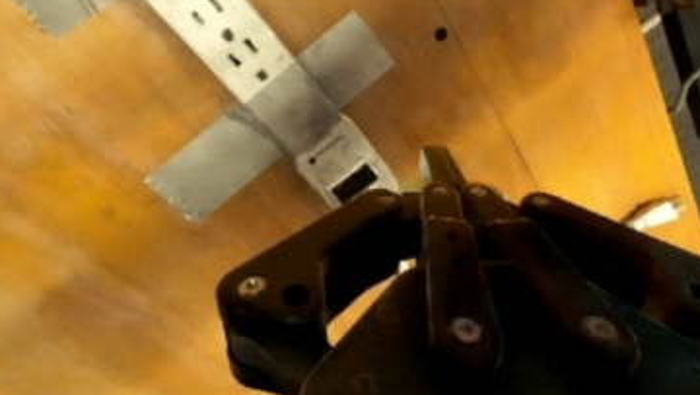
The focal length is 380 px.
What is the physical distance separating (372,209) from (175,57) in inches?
7.98

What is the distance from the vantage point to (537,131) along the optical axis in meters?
0.308

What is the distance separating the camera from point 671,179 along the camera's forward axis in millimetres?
354

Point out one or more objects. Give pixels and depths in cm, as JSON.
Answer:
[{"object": "white power strip", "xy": [209, 32], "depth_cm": 21.8}]

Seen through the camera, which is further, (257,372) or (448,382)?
(257,372)

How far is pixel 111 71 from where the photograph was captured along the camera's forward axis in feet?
0.802

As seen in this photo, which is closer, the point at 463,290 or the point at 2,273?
the point at 463,290

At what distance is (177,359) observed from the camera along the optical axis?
0.340 meters

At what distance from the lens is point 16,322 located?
0.303m

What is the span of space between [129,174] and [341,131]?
0.147 m

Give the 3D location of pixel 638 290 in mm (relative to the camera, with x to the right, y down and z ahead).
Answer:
(85, 27, 103)

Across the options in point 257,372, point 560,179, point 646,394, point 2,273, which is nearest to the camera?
point 646,394

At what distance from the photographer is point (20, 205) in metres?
0.270

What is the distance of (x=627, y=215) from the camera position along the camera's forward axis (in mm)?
362

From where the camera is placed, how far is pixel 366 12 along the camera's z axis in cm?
25.0

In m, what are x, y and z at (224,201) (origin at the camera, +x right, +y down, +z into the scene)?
(-0.089, 0.001, 0.290)

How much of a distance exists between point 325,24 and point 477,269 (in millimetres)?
220

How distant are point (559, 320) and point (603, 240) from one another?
4.2 cm
